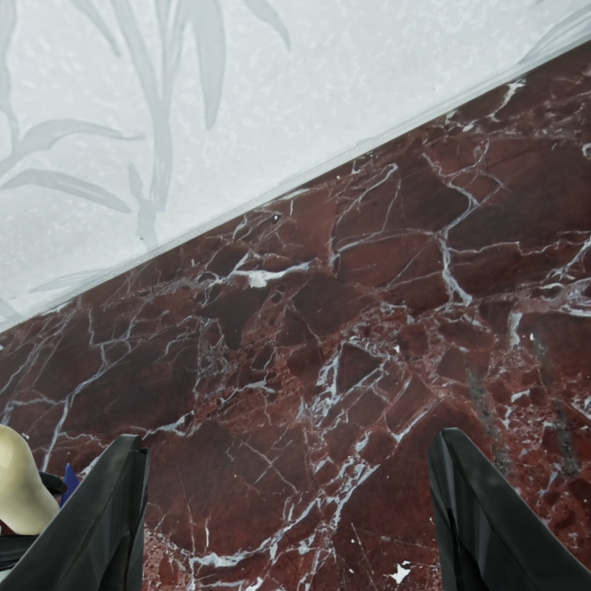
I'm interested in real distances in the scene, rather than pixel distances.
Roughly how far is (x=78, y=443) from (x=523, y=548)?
1.711ft

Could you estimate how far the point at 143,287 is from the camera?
0.617 metres

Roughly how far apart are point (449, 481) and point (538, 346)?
36.6 centimetres

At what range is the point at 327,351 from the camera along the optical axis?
488 mm

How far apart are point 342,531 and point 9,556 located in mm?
251

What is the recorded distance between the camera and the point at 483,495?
0.085m

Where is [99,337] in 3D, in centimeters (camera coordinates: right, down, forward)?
(-21.0, 4.4, 59.8)

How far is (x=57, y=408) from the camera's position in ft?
1.845

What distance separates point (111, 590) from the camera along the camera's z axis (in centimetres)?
9.2

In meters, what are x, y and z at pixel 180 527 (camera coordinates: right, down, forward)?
(-0.091, 0.182, 0.446)

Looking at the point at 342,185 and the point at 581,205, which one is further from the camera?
the point at 342,185

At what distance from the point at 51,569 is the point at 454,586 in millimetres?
63

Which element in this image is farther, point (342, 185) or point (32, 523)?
point (342, 185)

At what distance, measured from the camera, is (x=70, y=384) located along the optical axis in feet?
1.884

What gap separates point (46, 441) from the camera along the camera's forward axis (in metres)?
0.543

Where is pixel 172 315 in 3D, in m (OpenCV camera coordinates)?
(-0.128, 0.021, 0.578)

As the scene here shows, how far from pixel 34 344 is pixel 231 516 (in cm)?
33.1

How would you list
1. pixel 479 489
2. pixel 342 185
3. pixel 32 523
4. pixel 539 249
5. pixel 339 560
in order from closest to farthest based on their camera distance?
pixel 479 489
pixel 32 523
pixel 339 560
pixel 539 249
pixel 342 185

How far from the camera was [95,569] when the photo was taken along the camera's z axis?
0.255ft

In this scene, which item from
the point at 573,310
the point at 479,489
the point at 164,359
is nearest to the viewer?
the point at 479,489

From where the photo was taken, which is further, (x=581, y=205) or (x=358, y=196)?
(x=358, y=196)

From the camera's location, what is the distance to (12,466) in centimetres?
15.5

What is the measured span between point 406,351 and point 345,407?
0.067 metres
